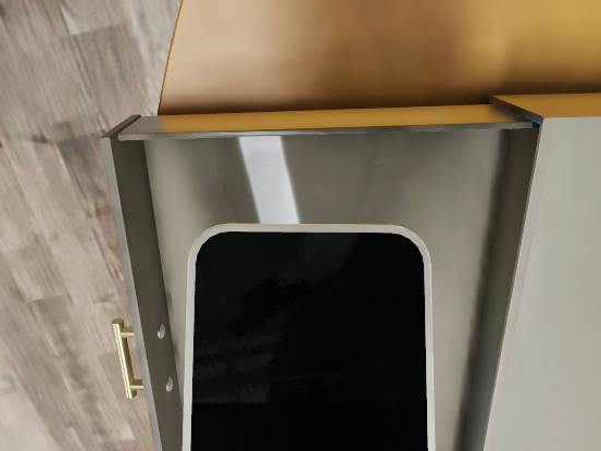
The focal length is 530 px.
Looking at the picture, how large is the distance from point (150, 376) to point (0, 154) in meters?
0.922

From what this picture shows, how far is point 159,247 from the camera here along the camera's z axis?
0.256 meters

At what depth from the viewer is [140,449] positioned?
126.5cm

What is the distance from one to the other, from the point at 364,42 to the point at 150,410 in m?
0.190

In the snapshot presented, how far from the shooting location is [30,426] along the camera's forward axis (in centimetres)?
122.7

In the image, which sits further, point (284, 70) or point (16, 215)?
point (16, 215)

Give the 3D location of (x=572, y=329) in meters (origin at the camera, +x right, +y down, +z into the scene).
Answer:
(0.113, 0.044, 0.223)

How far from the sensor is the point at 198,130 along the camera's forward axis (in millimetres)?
201

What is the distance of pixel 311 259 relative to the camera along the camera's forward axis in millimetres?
168

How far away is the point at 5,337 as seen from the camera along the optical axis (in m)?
1.131

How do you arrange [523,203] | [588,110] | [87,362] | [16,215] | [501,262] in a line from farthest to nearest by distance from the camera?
[87,362]
[16,215]
[501,262]
[523,203]
[588,110]

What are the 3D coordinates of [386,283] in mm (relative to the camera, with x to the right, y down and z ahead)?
(27, 18, 167)

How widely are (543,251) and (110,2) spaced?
2.916 ft

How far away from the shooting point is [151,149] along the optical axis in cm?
23.7

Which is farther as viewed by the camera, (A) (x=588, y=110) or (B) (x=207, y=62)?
(B) (x=207, y=62)

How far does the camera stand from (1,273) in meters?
1.072

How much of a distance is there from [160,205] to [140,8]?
30.31 inches

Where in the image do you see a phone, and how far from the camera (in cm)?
(330, 450), 15.9 cm
